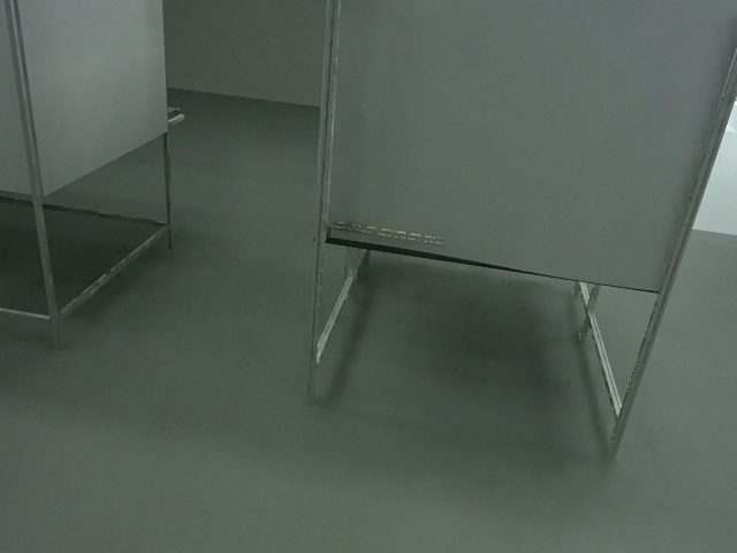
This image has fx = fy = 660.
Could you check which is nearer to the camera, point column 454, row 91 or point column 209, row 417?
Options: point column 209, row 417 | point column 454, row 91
point column 454, row 91
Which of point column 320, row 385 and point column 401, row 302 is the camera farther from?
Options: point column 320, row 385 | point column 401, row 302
point column 401, row 302
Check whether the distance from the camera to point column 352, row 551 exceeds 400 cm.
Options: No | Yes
No
